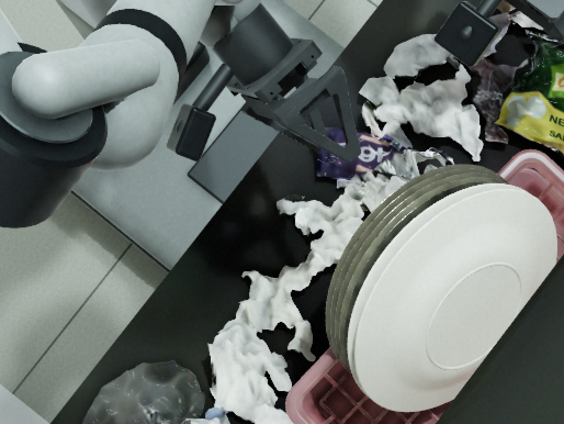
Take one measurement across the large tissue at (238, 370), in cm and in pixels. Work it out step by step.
Real size ≈ 9.0 cm
Endpoints: (211, 343), (274, 406)
Apparent size = √((274 − 211)² + (406 − 343)²) = 89 px
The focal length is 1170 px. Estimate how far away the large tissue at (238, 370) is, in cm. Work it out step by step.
Depth = focal length × real size / apparent size = 1170 × 9.0 / 89 = 118.3 cm
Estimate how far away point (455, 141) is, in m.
1.26
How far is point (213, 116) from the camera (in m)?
0.97
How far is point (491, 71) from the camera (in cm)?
125.6
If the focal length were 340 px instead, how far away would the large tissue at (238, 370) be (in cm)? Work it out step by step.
Depth = focal length × real size / apparent size = 340 × 9.0 / 89 = 34.4 cm
